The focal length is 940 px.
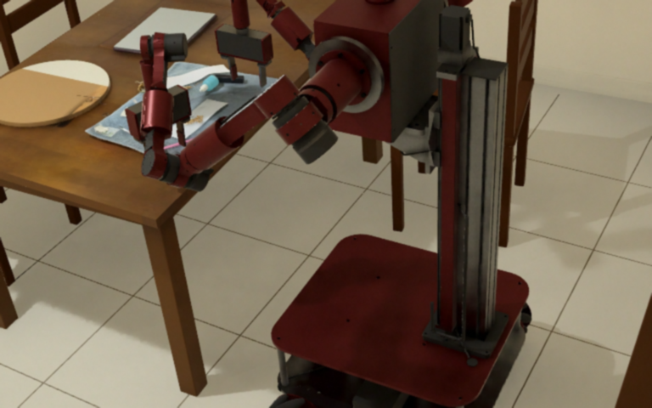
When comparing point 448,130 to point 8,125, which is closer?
point 448,130

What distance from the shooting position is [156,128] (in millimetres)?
2104

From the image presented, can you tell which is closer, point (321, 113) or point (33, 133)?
point (321, 113)

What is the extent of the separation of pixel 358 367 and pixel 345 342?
0.10 m

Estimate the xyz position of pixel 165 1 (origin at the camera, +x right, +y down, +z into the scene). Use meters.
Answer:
(-0.585, -0.736, 3.417)

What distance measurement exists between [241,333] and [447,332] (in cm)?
81.2

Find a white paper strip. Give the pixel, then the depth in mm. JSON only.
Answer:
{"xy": [202, 110], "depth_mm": 2750}

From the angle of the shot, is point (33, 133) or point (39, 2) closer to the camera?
point (33, 133)

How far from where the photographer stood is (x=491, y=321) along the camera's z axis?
2.52 metres

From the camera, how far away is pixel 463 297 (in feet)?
7.73

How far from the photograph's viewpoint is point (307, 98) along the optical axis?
1.89 metres

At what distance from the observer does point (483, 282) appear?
237.1 centimetres

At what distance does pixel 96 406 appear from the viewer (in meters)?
2.85

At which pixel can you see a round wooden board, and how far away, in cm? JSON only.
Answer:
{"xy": [45, 91], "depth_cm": 289.4}

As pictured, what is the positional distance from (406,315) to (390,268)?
20.9 centimetres

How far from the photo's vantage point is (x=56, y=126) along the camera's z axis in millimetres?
2753

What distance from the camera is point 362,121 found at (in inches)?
83.31

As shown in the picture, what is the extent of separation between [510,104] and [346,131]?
0.99 m

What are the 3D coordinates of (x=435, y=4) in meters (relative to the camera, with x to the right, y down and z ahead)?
(0.249, -0.454, 2.146)
